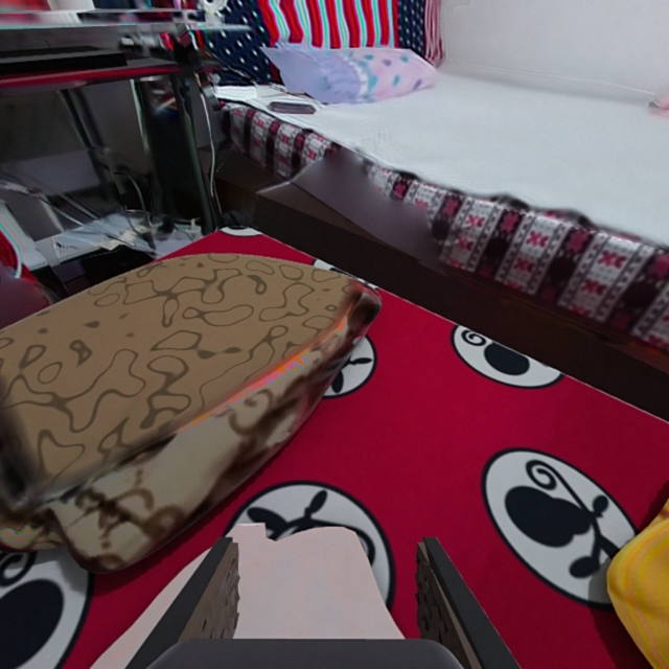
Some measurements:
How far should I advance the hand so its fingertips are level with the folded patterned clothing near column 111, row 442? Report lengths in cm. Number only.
14.9
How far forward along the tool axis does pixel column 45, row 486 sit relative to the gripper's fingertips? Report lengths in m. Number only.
0.129
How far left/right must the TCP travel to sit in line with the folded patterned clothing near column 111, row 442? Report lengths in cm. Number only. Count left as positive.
+16.4
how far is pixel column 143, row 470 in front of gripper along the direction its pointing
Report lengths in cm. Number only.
12.6
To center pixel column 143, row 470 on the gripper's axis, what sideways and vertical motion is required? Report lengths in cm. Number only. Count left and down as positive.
+12.7, +1.2
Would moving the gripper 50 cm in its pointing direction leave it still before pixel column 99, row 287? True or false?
false
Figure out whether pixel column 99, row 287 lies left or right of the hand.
left
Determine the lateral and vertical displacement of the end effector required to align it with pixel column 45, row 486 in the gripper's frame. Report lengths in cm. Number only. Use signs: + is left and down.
+19.5, +2.4
